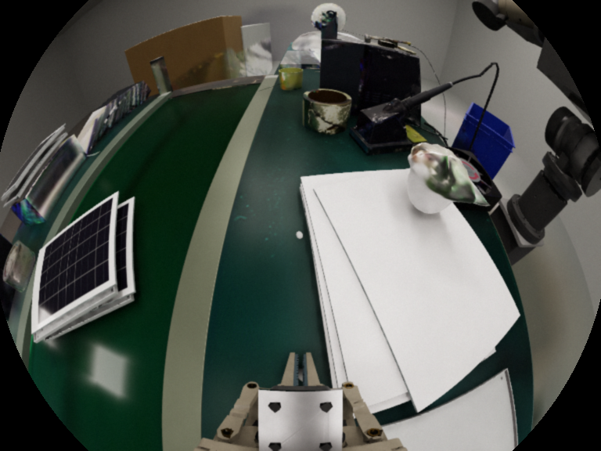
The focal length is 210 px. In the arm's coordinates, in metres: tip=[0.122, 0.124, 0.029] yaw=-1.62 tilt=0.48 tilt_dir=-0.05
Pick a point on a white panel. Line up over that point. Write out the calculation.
White panel: at (411, 276)
Going straight down, the gripper lands at: (300, 363)
Gap right in the image ≈ 0.107 m
Gap up in the image ≈ 0.071 m
Image right, in the arm's axes = (cos(yaw), sin(yaw)) = (cos(-1.62), sin(-1.62)) = (-0.049, -0.999)
Image up, in the arm's axes = (-sin(yaw), cos(yaw)) = (0.999, -0.049)
Move = gap right × image right + gap up × image up = 0.107 × (-0.049, -0.999) + 0.071 × (0.999, -0.049) = (0.066, -0.110) m
Goal = tip + move = (0.122, 0.124) + (0.066, -0.110) = (0.188, 0.014) m
Distance to move = √(0.066² + (-0.110)²) = 0.128 m
Already lined up (within 0.02 m)? 0.128 ≥ 0.02, so no
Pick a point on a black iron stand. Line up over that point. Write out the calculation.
Black iron stand: at (372, 130)
Going straight down, the gripper lands at: (300, 363)
Gap right in the image ≈ 0.118 m
Gap up in the image ≈ 0.313 m
Image right, in the arm's axes = (cos(yaw), sin(yaw)) = (cos(-1.62), sin(-1.62)) = (-0.049, -0.999)
Image up, in the arm's axes = (-sin(yaw), cos(yaw)) = (0.999, -0.049)
Move = gap right × image right + gap up × image up = 0.118 × (-0.049, -0.999) + 0.313 × (0.999, -0.049) = (0.307, -0.133) m
Goal = tip + move = (0.122, 0.124) + (0.307, -0.133) = (0.429, -0.009) m
Distance to move = √(0.307² + (-0.133)²) = 0.335 m
Already lined up (within 0.02 m)? 0.335 ≥ 0.02, so no
